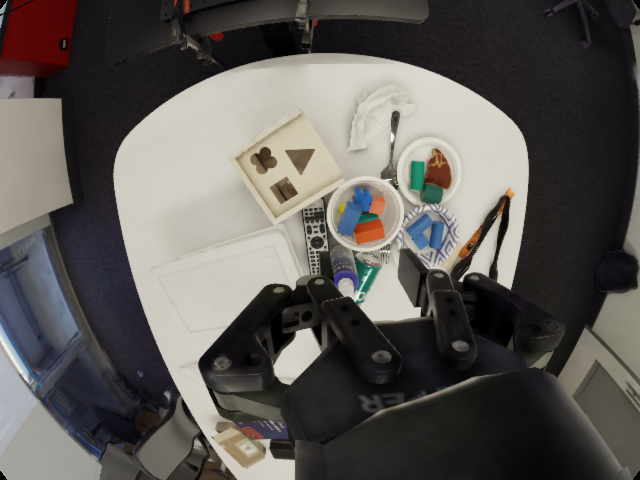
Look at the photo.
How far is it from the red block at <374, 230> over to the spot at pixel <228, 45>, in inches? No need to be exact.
48
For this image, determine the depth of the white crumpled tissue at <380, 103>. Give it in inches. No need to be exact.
18
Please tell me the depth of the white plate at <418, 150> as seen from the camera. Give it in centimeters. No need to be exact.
53
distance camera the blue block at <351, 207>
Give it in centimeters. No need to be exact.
51
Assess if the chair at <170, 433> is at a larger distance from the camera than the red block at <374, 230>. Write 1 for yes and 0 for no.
1
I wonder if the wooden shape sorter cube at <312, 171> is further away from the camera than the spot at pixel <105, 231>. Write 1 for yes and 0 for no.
0
